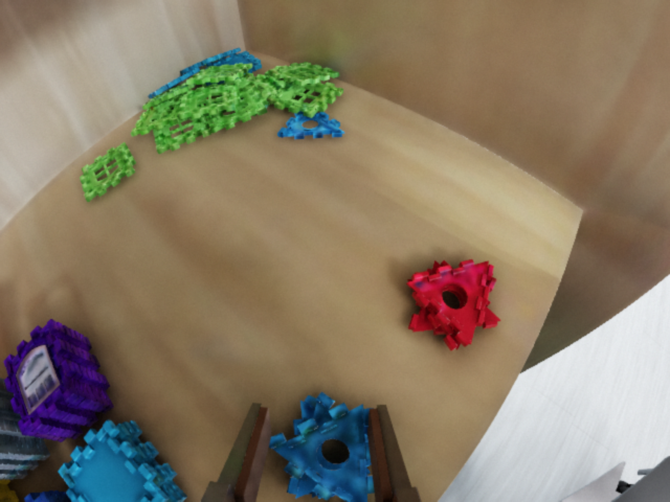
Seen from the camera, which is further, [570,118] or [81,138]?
[81,138]

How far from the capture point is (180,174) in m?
0.233

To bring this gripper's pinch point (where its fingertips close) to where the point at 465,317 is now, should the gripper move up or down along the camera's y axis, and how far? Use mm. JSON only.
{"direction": "up", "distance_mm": 35}

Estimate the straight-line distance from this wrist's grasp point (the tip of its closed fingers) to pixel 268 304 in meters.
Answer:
0.074

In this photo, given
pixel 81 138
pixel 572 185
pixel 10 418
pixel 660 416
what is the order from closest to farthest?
pixel 10 418 → pixel 572 185 → pixel 81 138 → pixel 660 416

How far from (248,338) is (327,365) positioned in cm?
4.3

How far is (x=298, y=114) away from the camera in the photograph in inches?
10.27

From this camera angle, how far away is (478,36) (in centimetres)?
18.4

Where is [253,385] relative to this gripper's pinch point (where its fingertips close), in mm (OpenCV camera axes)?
(-34, -2, 32)

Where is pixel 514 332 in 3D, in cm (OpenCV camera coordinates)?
(10.1, 4.5, 16.7)

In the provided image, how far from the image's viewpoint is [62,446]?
12.6cm

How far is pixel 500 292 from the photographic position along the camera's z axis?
0.180 metres

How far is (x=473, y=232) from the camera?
0.202 meters

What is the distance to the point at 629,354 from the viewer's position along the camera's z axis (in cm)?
87.3

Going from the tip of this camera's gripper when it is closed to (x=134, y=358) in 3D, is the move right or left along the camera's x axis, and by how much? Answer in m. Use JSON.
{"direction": "left", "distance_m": 0.106}

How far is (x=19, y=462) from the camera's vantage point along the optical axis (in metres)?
0.102

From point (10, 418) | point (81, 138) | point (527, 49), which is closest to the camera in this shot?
point (10, 418)

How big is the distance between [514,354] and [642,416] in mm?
1281

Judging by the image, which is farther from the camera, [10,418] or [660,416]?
[660,416]

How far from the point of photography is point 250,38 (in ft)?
1.093

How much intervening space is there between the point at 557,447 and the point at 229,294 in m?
1.088

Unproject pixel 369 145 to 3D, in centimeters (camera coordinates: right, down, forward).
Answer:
(2.6, -8.0, 24.5)

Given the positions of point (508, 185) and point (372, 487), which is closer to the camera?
point (372, 487)

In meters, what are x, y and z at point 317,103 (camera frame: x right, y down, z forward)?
(-0.015, -0.125, 0.266)

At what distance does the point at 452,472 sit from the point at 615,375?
1.217m

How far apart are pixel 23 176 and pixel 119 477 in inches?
11.31

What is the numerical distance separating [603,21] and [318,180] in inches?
8.53
